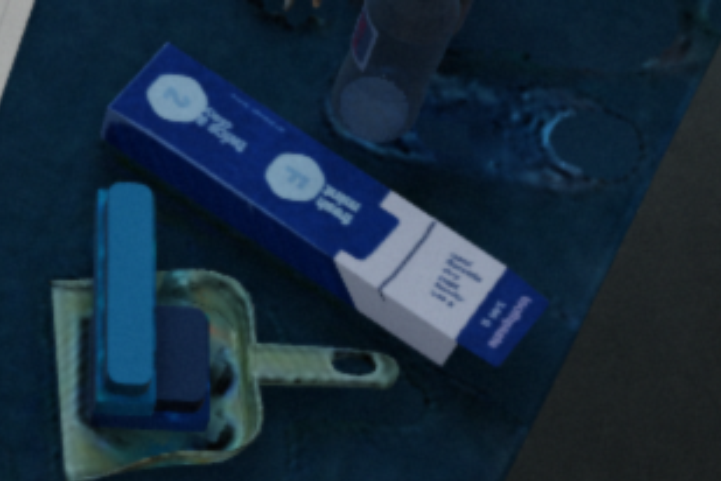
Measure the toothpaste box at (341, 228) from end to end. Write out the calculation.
True span ~ 27.7 cm
Edges: (128, 86), (517, 345)
Span in the image = sqrt((517 - 128)**2 + (345 - 86)**2) = 467 px
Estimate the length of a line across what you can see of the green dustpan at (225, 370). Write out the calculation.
True span ~ 10.9 cm
Edges: (217, 273), (233, 455)
Span in the image = sqrt((233 - 217)**2 + (455 - 273)**2) = 183 px
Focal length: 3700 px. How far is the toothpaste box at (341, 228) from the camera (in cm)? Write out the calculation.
Depth = focal length * true span / span in the image = 3700 * 27.7 / 467 = 219.5 cm
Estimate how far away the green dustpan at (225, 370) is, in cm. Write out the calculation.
Depth = focal length * true span / span in the image = 3700 * 10.9 / 183 = 220.4 cm
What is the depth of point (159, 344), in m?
2.13
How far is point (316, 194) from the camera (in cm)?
218.3
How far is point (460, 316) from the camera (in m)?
2.17
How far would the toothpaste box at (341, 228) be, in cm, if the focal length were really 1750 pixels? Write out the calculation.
Depth = focal length * true span / span in the image = 1750 * 27.7 / 467 = 103.8 cm
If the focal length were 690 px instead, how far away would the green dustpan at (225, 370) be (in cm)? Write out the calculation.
Depth = focal length * true span / span in the image = 690 * 10.9 / 183 = 41.1 cm
